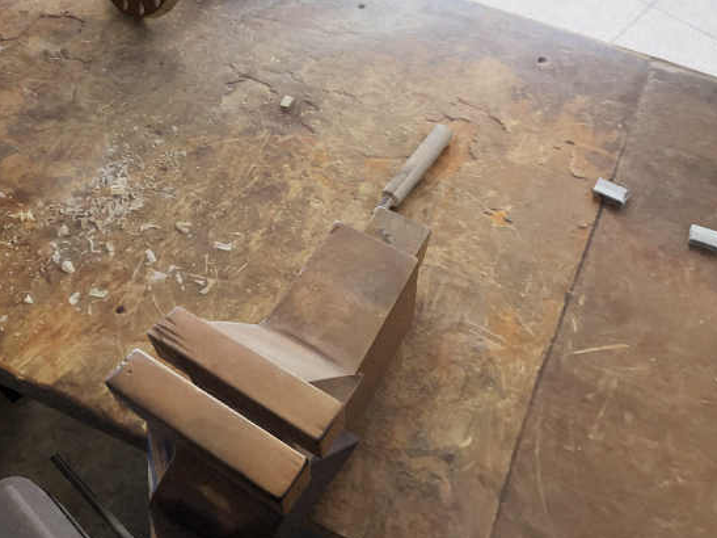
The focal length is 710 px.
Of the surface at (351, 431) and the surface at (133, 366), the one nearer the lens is the surface at (133, 366).
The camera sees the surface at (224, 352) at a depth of 37.4 cm.
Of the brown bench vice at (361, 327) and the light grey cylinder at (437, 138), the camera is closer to the brown bench vice.
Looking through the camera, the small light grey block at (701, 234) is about 58.8 cm away.
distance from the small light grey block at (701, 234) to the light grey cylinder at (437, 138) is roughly 24.2 cm
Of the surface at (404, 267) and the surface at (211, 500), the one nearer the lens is the surface at (211, 500).
